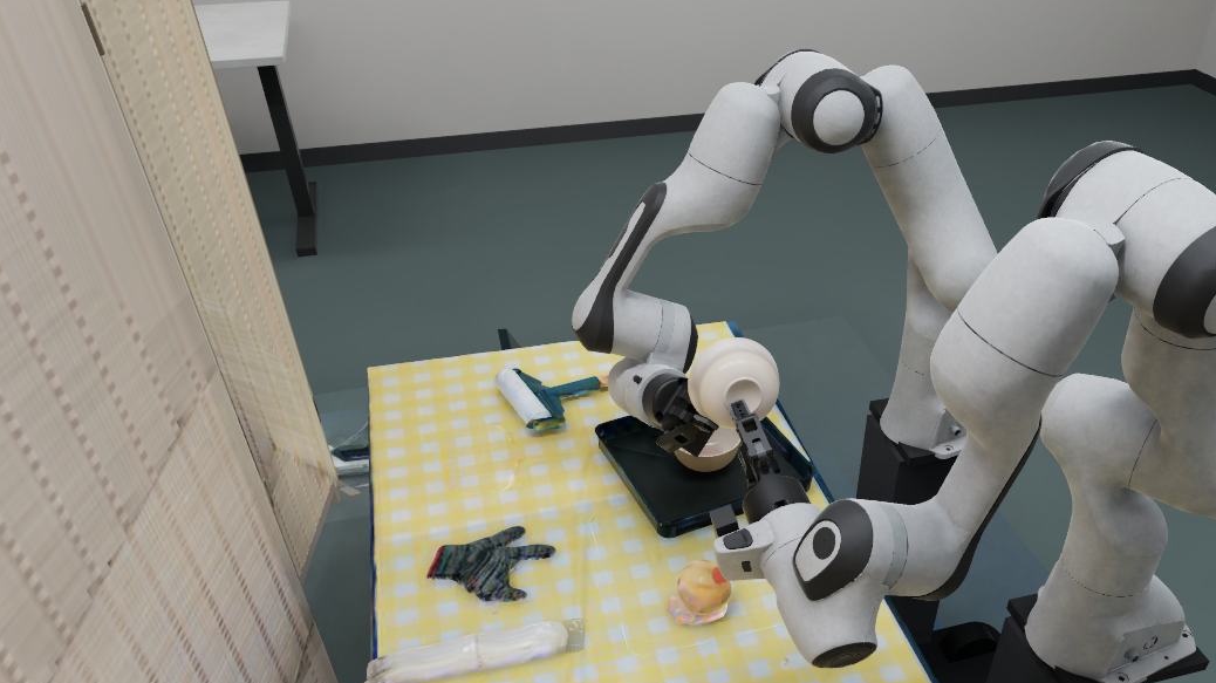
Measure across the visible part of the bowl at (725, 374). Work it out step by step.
True span ≈ 11.5 cm
Edges: (689, 395), (777, 369)
Apparent span = √((777 - 689)² + (395 - 369)²) = 92 px
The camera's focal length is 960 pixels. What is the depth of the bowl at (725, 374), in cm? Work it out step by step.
Depth = focal length × true span / apparent span = 960 × 11.5 / 92 = 120.0 cm
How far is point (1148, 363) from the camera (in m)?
0.960
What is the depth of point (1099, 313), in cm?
80.4
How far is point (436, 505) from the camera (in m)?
1.504
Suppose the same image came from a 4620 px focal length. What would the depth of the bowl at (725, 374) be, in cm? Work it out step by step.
Depth = focal length × true span / apparent span = 4620 × 11.5 / 92 = 577.5 cm
